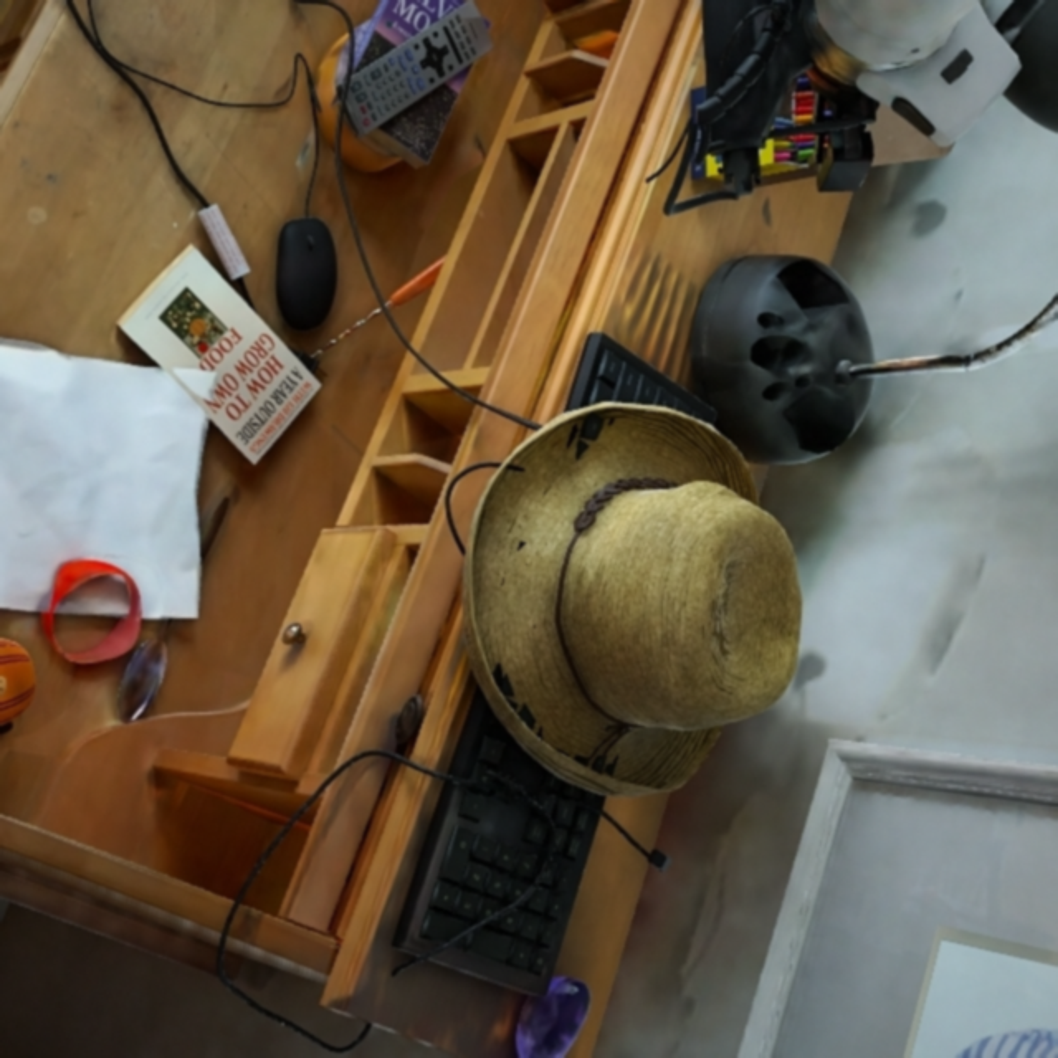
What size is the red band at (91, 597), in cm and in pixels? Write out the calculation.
True size ≈ 8.6 cm
Endpoints: (91, 560), (91, 662)
Size in the image = 662 − 560 = 102 px
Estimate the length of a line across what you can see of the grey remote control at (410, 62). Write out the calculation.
True size ≈ 4.8 cm
Endpoints: (400, 46), (429, 90)
Size in the image = √((429 − 400)² + (90 − 46)²) = 53 px
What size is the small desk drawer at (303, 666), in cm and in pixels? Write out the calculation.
True size ≈ 21.0 cm
Endpoints: (261, 774), (360, 527)
Size in the image = √((360 − 261)² + (774 − 527)²) = 266 px
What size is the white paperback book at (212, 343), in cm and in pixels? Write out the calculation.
True size ≈ 17.6 cm
Endpoints: (152, 281), (289, 423)
Size in the image = √((289 − 152)² + (423 − 281)²) = 197 px
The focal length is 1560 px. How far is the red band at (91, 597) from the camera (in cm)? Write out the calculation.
Depth = focal length × true size ÷ size in the image = 1560 × 8.6 ÷ 102 = 131.5 cm
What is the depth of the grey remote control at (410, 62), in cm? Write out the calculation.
Depth = focal length × true size ÷ size in the image = 1560 × 4.8 ÷ 53 = 141.3 cm
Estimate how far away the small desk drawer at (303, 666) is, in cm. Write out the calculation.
Depth = focal length × true size ÷ size in the image = 1560 × 21.0 ÷ 266 = 123.2 cm
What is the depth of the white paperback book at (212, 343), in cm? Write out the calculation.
Depth = focal length × true size ÷ size in the image = 1560 × 17.6 ÷ 197 = 139.4 cm
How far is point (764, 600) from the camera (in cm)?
108.0
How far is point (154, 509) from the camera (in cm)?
135.1
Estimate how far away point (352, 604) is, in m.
1.21
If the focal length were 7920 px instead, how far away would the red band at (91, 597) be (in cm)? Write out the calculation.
Depth = focal length × true size ÷ size in the image = 7920 × 8.6 ÷ 102 = 667.8 cm
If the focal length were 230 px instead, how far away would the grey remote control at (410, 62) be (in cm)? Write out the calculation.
Depth = focal length × true size ÷ size in the image = 230 × 4.8 ÷ 53 = 20.8 cm
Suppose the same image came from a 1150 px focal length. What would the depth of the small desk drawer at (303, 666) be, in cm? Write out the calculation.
Depth = focal length × true size ÷ size in the image = 1150 × 21.0 ÷ 266 = 90.8 cm
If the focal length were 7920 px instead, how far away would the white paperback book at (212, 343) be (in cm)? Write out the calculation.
Depth = focal length × true size ÷ size in the image = 7920 × 17.6 ÷ 197 = 707.6 cm
